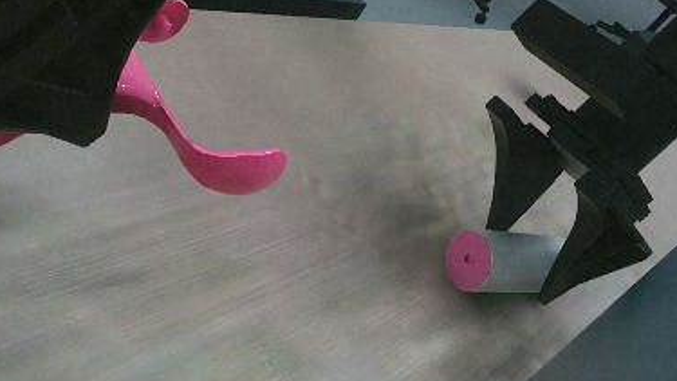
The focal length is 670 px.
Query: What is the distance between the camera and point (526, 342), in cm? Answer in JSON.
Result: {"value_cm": 46.7}
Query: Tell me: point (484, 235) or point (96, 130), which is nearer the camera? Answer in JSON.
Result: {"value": "point (96, 130)"}
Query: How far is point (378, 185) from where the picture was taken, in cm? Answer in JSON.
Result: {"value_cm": 50.4}
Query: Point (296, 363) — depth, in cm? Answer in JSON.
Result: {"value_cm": 35.2}
